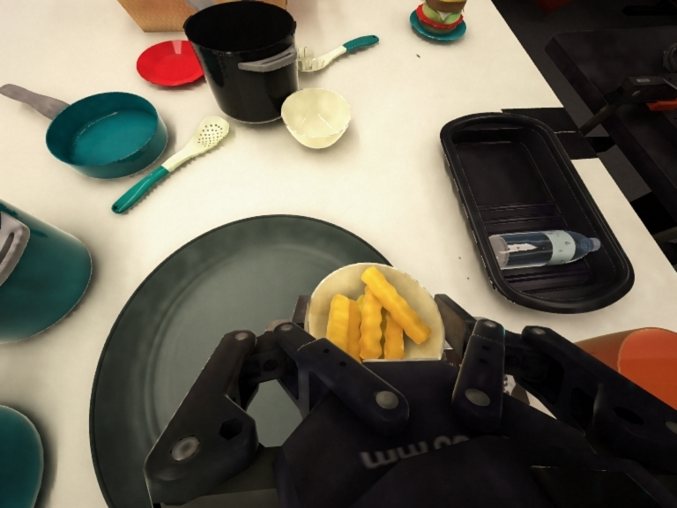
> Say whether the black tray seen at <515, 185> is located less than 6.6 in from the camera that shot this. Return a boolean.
False
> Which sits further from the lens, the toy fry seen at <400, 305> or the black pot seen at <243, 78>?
black pot
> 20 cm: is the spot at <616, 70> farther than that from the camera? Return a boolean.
True
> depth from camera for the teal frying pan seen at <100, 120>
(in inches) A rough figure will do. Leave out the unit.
12
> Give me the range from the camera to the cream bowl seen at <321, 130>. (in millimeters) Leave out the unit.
324
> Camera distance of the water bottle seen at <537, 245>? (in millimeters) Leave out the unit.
240
